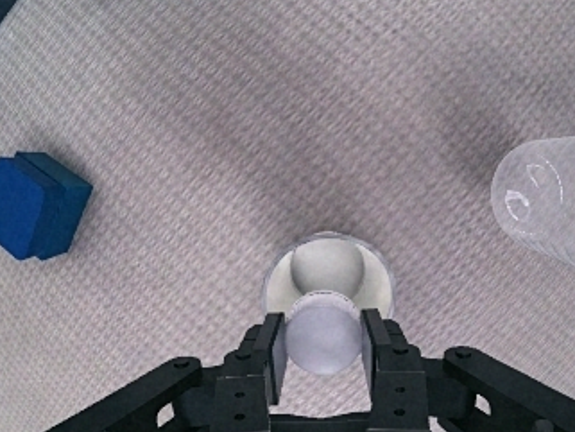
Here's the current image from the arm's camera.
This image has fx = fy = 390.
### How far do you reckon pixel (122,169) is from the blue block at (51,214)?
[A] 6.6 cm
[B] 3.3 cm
A

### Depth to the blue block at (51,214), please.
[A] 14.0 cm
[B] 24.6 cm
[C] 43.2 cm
B

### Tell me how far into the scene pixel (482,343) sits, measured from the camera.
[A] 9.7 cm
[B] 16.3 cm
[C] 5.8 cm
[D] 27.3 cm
D

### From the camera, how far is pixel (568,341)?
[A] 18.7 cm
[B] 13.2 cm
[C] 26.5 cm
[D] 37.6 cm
C

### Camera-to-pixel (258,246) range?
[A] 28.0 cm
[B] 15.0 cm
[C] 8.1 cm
A

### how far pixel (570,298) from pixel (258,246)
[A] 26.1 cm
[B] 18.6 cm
A

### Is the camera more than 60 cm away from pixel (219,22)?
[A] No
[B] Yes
A

